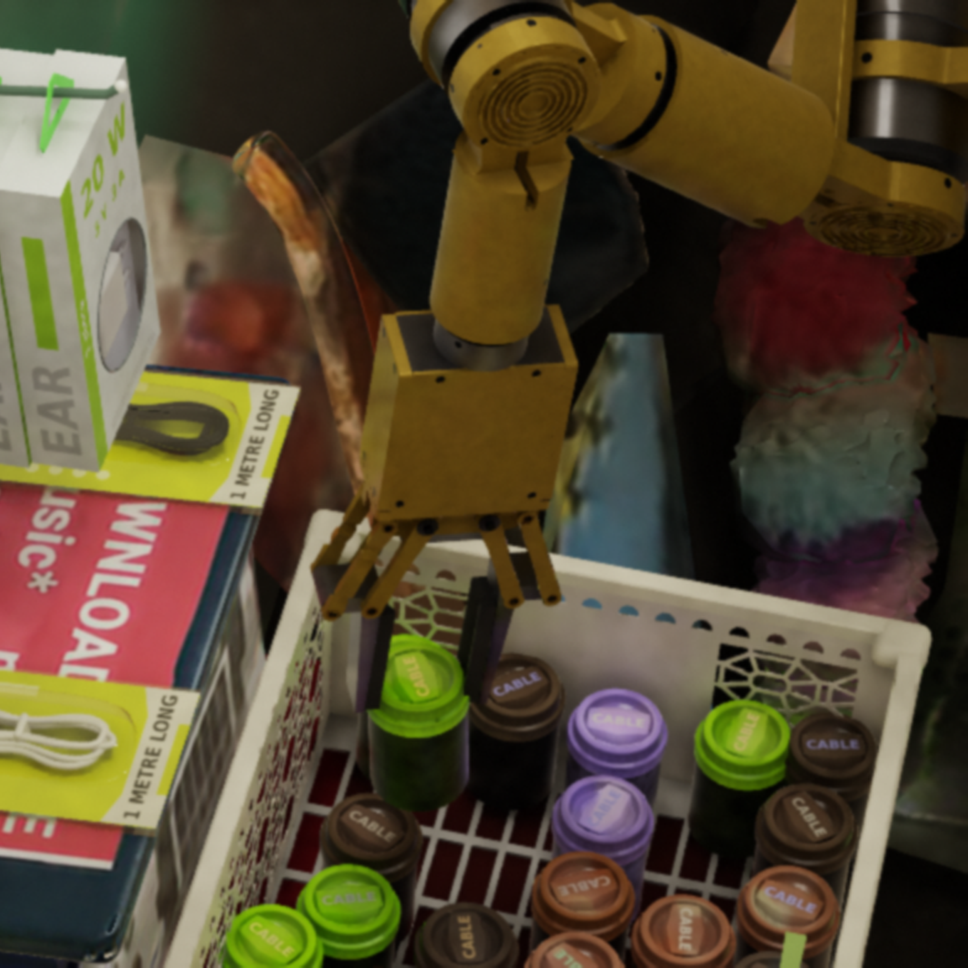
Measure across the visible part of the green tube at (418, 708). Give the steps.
True size ≈ 8.4 cm
Edges: (416, 811), (420, 642)
Size in pixels = √((420 − 416)² + (811 − 642)²) = 169 px
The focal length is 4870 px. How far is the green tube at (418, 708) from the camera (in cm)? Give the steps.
Depth = focal length × true size ÷ size in pixels = 4870 × 8.4 ÷ 169 = 242.1 cm
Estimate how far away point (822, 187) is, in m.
2.21
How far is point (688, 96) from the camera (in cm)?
212.2
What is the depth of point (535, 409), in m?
2.18
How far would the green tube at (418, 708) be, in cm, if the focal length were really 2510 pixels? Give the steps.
Depth = focal length × true size ÷ size in pixels = 2510 × 8.4 ÷ 169 = 124.8 cm
